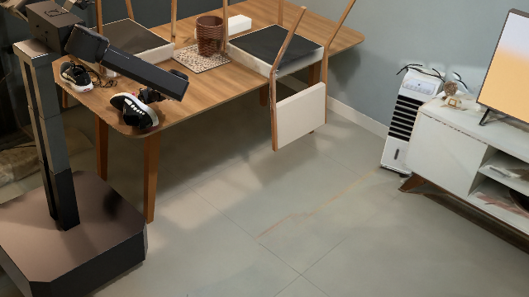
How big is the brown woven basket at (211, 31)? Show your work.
Physical size ≈ 23.8 cm
Edges: (209, 14), (209, 56)
Size in the image = 56 - 14 = 42 px
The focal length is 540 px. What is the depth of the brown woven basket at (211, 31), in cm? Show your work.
Depth = focal length × physical size / size in the image = 540 × 23.8 / 42 = 306.0 cm
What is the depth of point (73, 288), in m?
2.45
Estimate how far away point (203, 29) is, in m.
2.90
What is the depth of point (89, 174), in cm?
291.5
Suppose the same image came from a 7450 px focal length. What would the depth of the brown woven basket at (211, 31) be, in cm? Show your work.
Depth = focal length × physical size / size in the image = 7450 × 23.8 / 42 = 4221.7 cm
